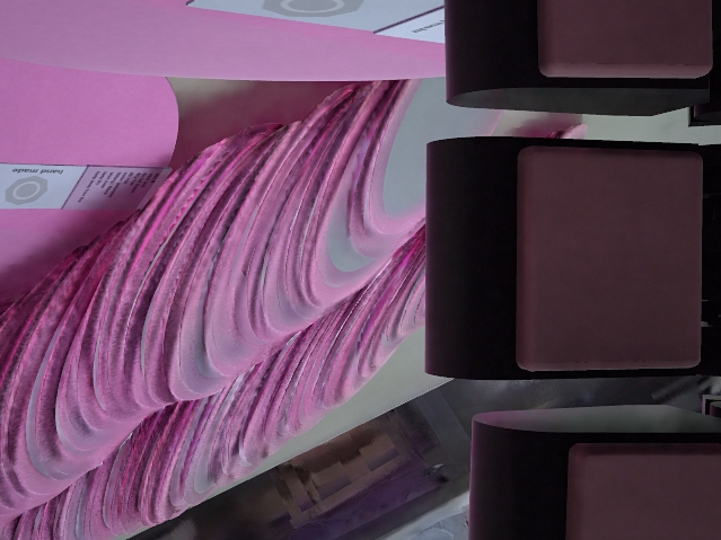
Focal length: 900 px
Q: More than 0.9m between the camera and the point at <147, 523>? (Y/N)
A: N
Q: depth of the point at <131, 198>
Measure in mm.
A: About 413mm
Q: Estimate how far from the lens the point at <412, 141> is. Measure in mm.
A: About 467mm
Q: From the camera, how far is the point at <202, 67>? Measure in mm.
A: About 216mm
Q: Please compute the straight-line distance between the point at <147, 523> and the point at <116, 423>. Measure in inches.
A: About 5.8in
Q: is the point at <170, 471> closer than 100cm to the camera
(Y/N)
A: Y
